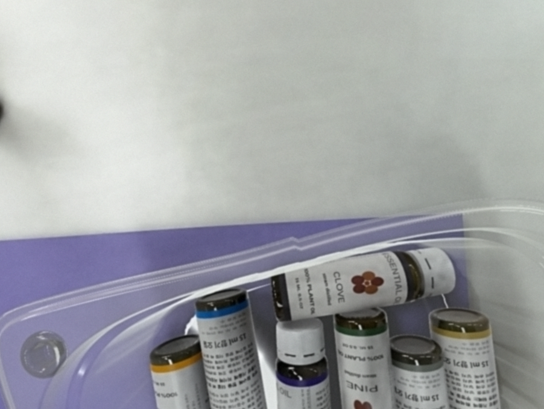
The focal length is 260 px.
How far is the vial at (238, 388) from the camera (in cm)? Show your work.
True span ≈ 2.3 cm
Opposite edges: (208, 393), (263, 385)
Apparent span = sqrt((263 - 208)^2 + (393 - 385)^2) = 56 px
Distance from the camera = focal length * true span / apparent span = 260 * 2.3 / 56 = 10.7 cm
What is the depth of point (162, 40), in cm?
13.7
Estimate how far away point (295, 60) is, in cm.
13.9
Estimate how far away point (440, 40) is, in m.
0.141
